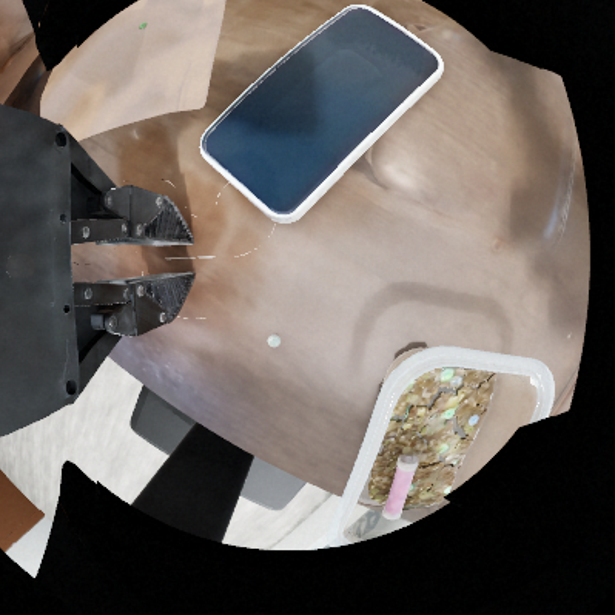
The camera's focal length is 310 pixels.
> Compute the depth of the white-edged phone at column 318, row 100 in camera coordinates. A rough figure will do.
16 cm
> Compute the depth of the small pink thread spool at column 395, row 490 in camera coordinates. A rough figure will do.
19 cm
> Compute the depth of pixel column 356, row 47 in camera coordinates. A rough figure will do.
15 cm
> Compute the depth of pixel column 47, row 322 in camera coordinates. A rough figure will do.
6 cm
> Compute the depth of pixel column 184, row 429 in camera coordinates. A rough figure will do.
81 cm
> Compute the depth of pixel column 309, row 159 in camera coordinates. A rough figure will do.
16 cm
